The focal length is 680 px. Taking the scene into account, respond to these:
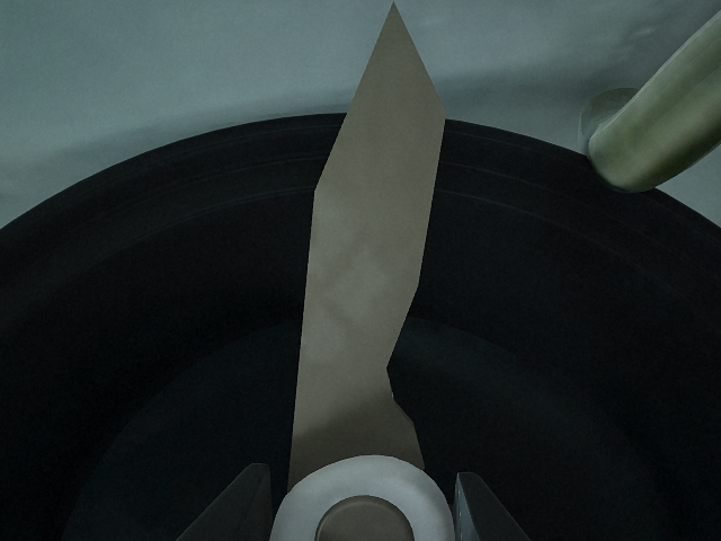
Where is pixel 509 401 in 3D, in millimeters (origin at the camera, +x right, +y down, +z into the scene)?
(43, 38, 195)

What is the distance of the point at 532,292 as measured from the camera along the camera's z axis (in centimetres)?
16.4

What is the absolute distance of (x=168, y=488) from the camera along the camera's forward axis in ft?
0.632

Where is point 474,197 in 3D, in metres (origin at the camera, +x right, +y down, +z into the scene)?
(0.023, -0.015, 0.139)

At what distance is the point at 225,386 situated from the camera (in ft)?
0.645

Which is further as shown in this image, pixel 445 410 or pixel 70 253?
pixel 445 410

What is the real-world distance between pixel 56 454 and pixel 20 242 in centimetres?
6.7

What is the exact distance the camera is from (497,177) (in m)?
0.139

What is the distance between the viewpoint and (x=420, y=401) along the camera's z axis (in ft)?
0.658

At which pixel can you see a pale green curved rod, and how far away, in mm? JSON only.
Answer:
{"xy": [661, 127], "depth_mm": 108}

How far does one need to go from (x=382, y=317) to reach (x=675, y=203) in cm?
6.6

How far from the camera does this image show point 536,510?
193 mm

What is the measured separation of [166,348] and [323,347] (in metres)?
0.091

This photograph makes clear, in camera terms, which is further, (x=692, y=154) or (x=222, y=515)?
(x=692, y=154)

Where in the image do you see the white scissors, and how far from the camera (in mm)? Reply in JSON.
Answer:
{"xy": [341, 477], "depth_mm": 101}

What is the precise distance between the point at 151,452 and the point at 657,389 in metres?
0.135

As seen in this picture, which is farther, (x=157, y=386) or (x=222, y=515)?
(x=157, y=386)

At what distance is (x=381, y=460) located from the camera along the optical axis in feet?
0.338

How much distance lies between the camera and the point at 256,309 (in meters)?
0.188
